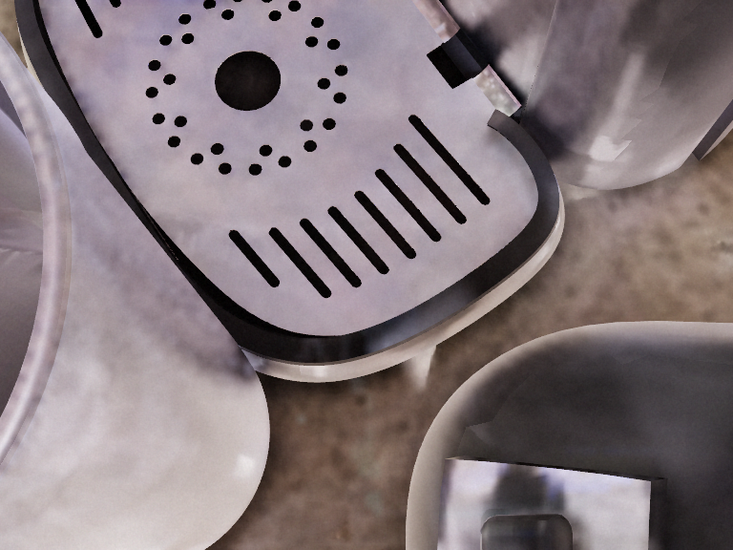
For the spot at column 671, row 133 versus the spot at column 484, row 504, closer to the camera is the spot at column 484, row 504.
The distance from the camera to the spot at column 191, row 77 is 0.291 m.
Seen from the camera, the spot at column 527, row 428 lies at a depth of 0.213 m.
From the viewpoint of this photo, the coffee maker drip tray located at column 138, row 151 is 0.286 m away.
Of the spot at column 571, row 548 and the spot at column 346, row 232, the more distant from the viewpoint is the spot at column 346, row 232.
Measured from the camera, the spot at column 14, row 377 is 0.275 m away.
